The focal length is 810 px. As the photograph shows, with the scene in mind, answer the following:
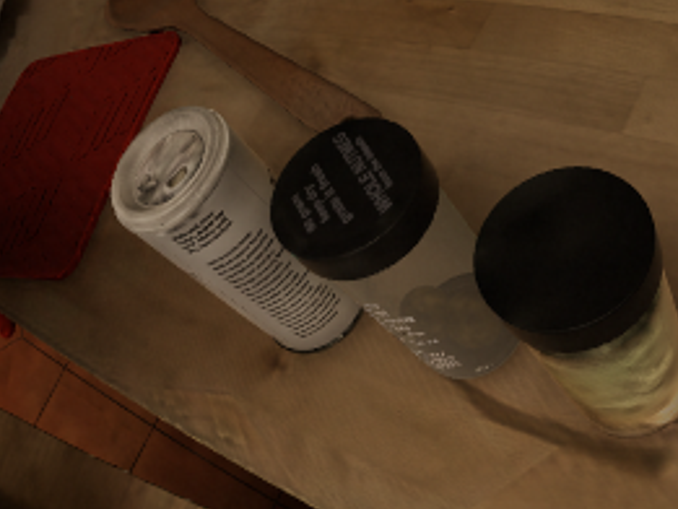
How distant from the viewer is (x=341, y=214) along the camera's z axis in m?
0.23

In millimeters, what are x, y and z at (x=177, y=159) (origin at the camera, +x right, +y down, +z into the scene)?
(-57, -33, 278)

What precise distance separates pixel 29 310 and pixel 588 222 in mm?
371

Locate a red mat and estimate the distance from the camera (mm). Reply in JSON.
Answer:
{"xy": [32, 146], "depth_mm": 551}

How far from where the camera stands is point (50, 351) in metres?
1.90

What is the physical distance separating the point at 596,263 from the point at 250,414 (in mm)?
202

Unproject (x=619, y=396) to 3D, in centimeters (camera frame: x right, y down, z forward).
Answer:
(8.1, 4.2, 22.2)

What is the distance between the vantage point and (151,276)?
42.3 cm

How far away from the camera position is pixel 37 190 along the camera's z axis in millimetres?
518

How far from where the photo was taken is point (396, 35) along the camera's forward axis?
1.387ft

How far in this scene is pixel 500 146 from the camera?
1.155 ft

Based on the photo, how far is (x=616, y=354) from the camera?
0.20 meters

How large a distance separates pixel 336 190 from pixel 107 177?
28.6cm

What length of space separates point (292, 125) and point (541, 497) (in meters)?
0.24

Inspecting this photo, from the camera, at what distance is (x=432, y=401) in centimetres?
30.8
